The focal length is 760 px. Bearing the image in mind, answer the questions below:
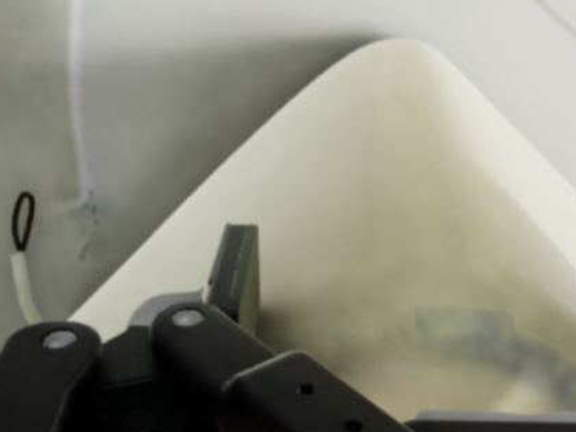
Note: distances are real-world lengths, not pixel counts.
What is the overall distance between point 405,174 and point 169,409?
10.1cm

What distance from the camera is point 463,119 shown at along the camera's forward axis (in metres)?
0.255

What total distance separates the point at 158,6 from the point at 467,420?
38.3 cm

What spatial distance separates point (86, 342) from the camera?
11.4 centimetres

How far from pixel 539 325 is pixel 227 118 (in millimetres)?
347

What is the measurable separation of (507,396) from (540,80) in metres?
0.340

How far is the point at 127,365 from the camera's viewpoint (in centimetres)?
11.9

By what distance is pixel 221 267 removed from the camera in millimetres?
142

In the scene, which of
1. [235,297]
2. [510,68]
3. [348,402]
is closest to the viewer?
[348,402]

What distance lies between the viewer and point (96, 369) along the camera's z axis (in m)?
0.113

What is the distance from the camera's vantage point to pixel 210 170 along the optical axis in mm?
476

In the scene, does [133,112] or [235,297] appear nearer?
[235,297]

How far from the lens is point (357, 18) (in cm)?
43.2

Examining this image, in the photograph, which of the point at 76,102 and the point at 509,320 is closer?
the point at 509,320

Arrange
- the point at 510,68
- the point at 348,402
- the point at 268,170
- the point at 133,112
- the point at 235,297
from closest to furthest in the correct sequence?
the point at 348,402
the point at 235,297
the point at 268,170
the point at 510,68
the point at 133,112

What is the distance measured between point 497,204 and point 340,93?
0.489 ft

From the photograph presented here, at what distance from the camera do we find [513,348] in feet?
0.432

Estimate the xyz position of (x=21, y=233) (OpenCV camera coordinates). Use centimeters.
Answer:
(-17.3, 1.1, 50.7)

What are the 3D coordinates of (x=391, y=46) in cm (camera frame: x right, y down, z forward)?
(5.2, -8.5, 37.7)

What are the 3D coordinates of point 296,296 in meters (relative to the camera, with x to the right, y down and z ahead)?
(0.002, 0.017, 0.159)

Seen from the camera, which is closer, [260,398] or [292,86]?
[260,398]

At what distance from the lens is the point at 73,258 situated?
510 millimetres
